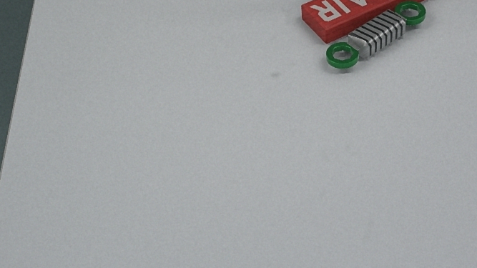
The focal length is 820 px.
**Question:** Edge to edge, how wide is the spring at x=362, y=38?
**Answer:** 1.7 centimeters

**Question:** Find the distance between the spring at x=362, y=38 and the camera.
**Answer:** 45.2 centimeters

